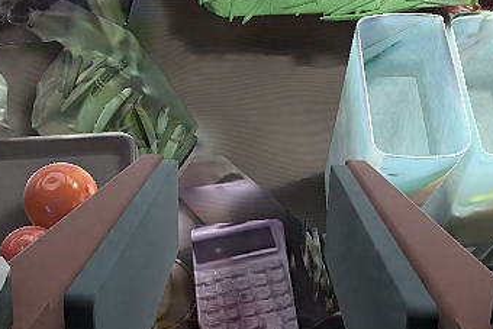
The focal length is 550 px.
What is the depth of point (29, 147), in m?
0.433
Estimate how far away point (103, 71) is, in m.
0.733
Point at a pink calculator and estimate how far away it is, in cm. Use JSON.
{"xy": [241, 265], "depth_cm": 63.9}
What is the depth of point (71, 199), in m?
0.373
